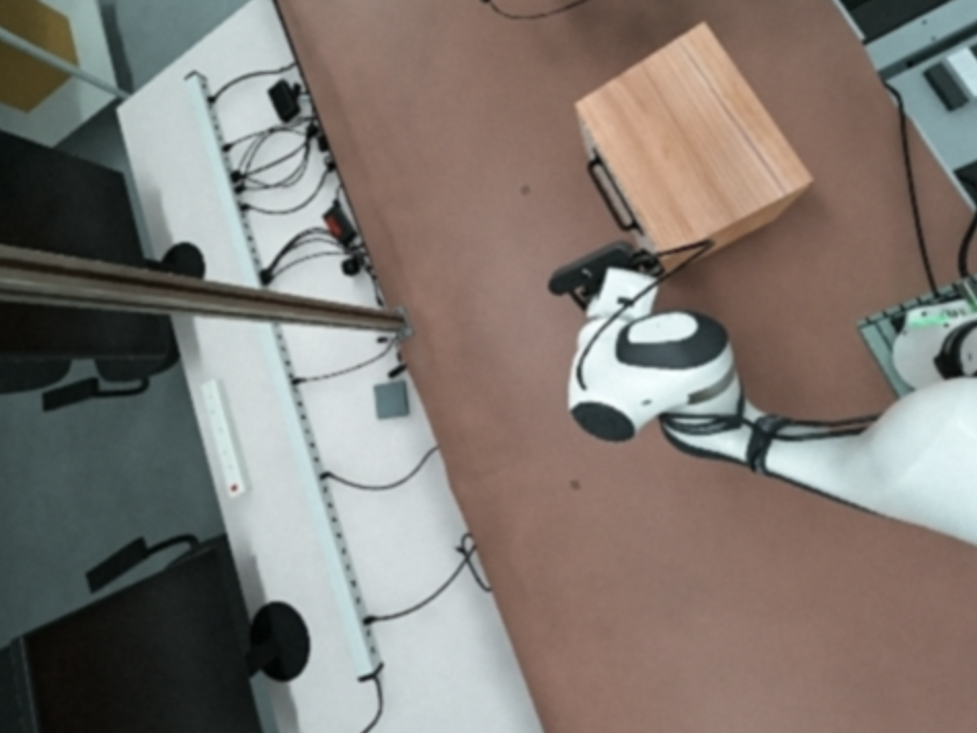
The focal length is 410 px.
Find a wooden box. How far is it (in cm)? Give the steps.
Location: (696, 177)
Edges: (630, 68), (737, 237)
Size in pixels = √((737 - 630)² + (237 - 68)²) = 200 px
Actual size ≈ 37.2 cm
Depth = focal length · actual size / size in pixels = 410 · 37.2 / 200 = 76.3 cm
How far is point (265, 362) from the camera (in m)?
1.202
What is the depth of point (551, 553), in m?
0.931
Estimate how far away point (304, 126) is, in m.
1.233
